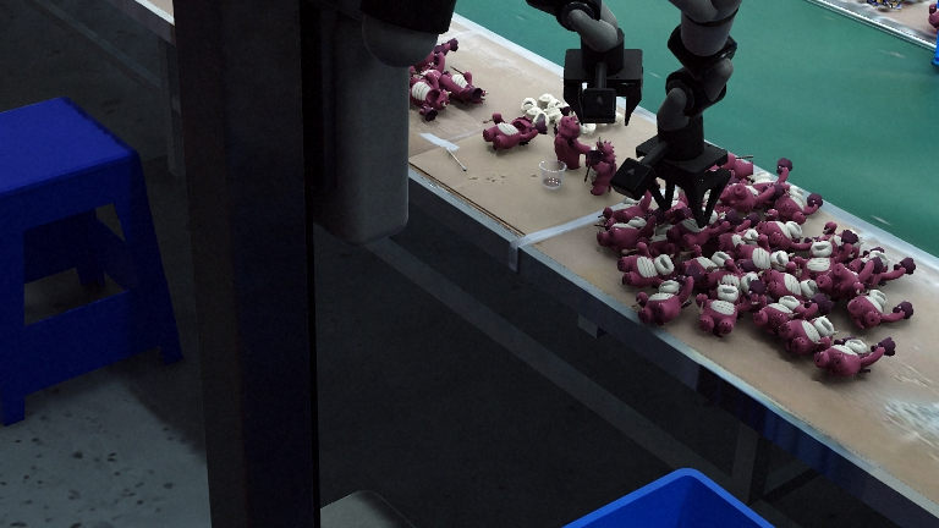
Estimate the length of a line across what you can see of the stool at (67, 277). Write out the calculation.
Physical size ≈ 53.3 cm
Endpoints: (30, 105), (88, 372)
Size in pixels = sqrt((88 - 30)^2 + (372 - 105)^2) = 273 px
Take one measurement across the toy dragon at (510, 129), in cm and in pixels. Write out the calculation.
Physical size ≈ 9.3 cm
Endpoints: (482, 134), (545, 123)
Size in pixels = sqrt((545 - 482)^2 + (134 - 123)^2) = 64 px
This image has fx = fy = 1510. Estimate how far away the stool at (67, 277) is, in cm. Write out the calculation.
Depth = focal length * physical size / size in pixels = 1510 * 53.3 / 273 = 294.8 cm
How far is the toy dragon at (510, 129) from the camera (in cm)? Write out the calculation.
Depth = focal length * physical size / size in pixels = 1510 * 9.3 / 64 = 219.4 cm
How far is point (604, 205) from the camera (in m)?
2.093
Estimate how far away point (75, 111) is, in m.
2.947
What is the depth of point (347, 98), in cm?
165.4
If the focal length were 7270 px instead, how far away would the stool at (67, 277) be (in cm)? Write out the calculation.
Depth = focal length * physical size / size in pixels = 7270 * 53.3 / 273 = 1419.4 cm
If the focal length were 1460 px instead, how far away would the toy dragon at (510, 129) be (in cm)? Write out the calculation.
Depth = focal length * physical size / size in pixels = 1460 * 9.3 / 64 = 212.2 cm
